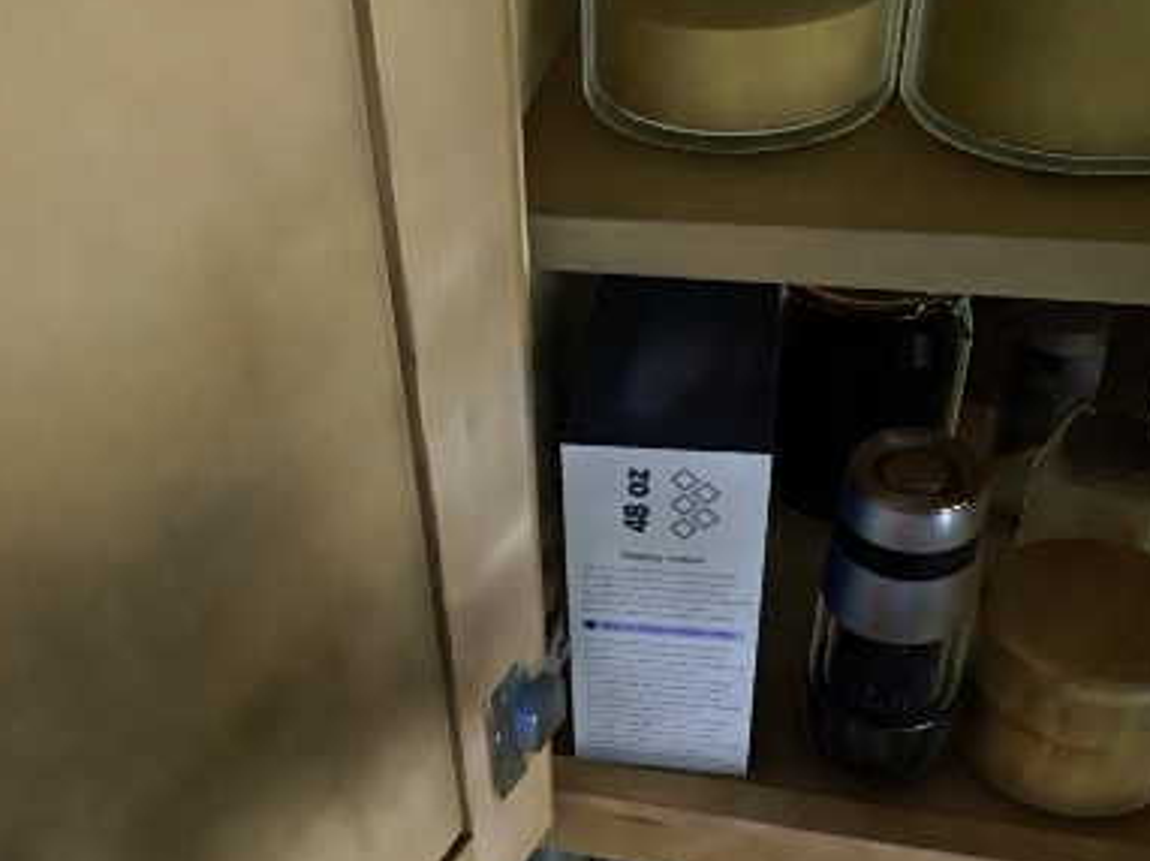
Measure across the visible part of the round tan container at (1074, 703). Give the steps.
True span ≈ 10.8 cm
Edge pixels: (1040, 806), (1127, 545)
Apparent span = √((1127 − 1040)² + (806 − 545)²) = 275 px
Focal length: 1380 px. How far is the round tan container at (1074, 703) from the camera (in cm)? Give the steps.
Distance from the camera = focal length × true span / apparent span = 1380 × 10.8 / 275 = 54.2 cm
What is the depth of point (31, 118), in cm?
23.8
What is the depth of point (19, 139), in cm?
23.7
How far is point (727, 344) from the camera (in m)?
0.506
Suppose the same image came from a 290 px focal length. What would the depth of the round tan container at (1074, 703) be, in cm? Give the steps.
Distance from the camera = focal length × true span / apparent span = 290 × 10.8 / 275 = 11.4 cm
